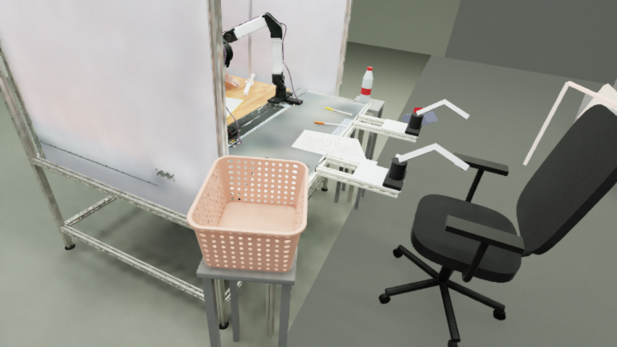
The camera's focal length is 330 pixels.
What's the camera's distance to the pink basket at (245, 234)? 0.78 m
Which is more close to camera, pixel (228, 332) or the bottle at (366, 91)? pixel (228, 332)
distance the bottle at (366, 91) and the pink basket at (245, 234) 1.47 m
Estimate the distance that separates pixel (230, 214) and pixel (169, 116). 0.38 m
Which is closer to where the photo was taken from, pixel (305, 242) or pixel (230, 214)? pixel (230, 214)
Which one's further back, pixel (14, 246) or pixel (66, 108)? pixel (14, 246)
